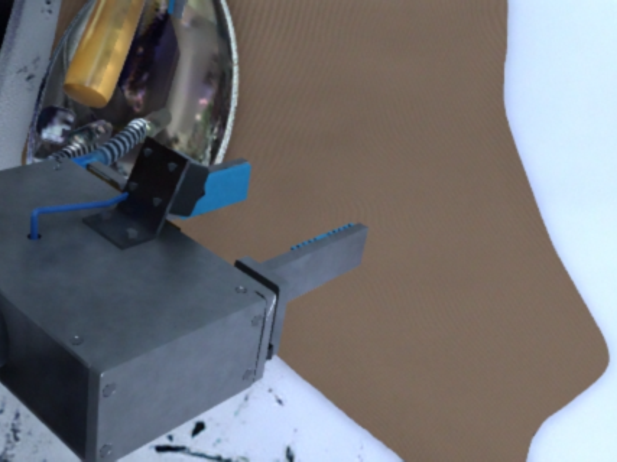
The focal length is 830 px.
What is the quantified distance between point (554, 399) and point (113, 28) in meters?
0.39

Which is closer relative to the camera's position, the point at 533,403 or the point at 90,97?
the point at 90,97

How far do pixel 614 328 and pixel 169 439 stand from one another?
0.33 metres

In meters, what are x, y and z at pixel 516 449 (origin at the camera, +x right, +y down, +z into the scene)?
(0.143, 0.150, 0.570)

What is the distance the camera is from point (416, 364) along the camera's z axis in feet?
1.92

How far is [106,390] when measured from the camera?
0.903 feet

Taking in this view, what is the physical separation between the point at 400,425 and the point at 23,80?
38.4cm

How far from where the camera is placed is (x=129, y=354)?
280 millimetres

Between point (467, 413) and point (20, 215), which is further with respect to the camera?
point (467, 413)

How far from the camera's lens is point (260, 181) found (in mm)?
617

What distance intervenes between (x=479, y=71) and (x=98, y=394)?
45.8cm

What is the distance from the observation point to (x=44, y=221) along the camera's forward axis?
347 millimetres

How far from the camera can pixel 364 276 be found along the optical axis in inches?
23.59

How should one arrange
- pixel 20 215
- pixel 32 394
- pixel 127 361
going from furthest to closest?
pixel 20 215 > pixel 32 394 > pixel 127 361

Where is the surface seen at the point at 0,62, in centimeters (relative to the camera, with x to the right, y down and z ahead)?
(-23.8, -13.0, 65.0)

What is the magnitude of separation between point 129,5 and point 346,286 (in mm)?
241

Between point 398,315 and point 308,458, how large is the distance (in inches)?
4.62

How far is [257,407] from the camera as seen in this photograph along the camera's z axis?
1.903ft

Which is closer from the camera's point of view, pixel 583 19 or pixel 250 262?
pixel 250 262

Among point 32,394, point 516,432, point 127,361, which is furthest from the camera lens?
point 516,432

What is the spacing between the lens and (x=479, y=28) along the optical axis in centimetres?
65.6

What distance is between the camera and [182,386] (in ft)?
1.00

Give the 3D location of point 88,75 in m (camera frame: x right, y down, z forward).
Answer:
(-0.135, -0.096, 0.516)
